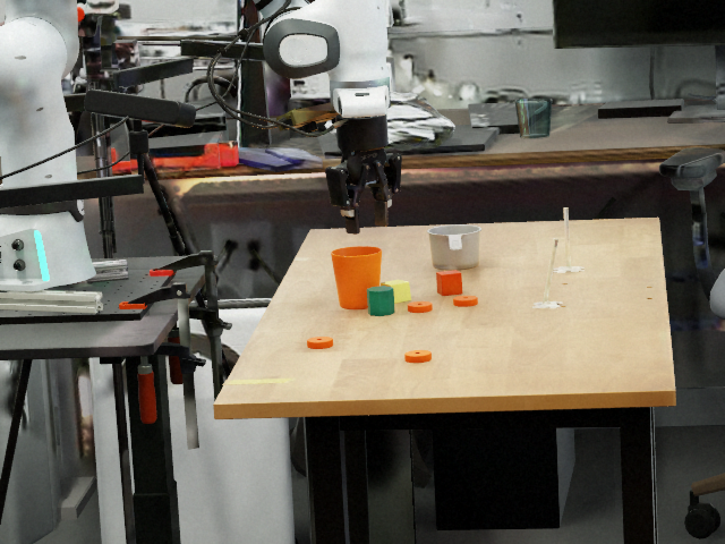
Report the depth value at the orange cup at pixel column 351, row 263.
Answer: Roughly 3.97m.
Checking: how far is the thin rod at pixel column 548, row 305 from the orange cup at pixel column 351, row 263?
Answer: Roughly 0.30m.
How far off is the green octagonal block at pixel column 378, row 296 from whoever took this picture?
Answer: Roughly 3.93m.
What's the straight distance from the gray cup at pixel column 465, row 243 over to the surface at column 139, row 443?
Answer: Roughly 0.62m.
So how far away from us is the red block at pixel column 448, row 282 in this picture?
Answer: Roughly 4.05m.
